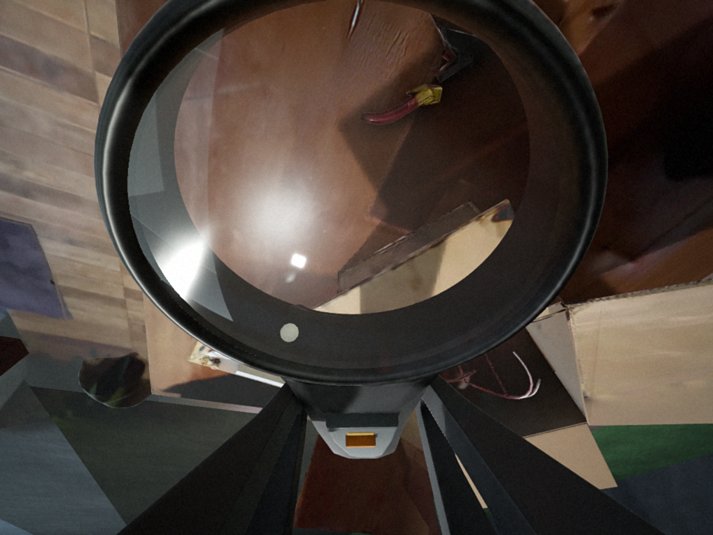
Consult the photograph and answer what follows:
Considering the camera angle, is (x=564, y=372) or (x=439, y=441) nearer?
(x=439, y=441)

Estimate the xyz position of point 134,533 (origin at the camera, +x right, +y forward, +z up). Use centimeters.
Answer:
(-3.6, 4.3, -4.3)

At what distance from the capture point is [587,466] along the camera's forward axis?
350 mm

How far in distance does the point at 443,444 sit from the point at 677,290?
0.621 feet

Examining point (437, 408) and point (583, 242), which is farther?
point (437, 408)

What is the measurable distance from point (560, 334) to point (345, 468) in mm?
239

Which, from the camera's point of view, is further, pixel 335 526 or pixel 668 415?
pixel 668 415

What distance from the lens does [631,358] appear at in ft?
0.719

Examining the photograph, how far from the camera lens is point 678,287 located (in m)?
0.162

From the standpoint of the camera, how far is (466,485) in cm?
8.0

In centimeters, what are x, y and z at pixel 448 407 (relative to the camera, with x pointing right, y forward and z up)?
(2.5, 7.0, -3.7)

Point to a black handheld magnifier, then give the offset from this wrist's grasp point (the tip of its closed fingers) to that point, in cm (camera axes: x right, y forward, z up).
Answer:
[391,251], offset (0.4, -6.8, 4.7)

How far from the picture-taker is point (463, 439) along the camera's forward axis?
0.202 feet

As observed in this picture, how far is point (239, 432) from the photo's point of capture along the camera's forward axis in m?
0.067

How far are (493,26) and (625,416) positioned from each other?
0.439 meters

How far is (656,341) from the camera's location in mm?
198

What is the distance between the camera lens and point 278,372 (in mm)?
70

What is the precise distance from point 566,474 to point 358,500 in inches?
11.46
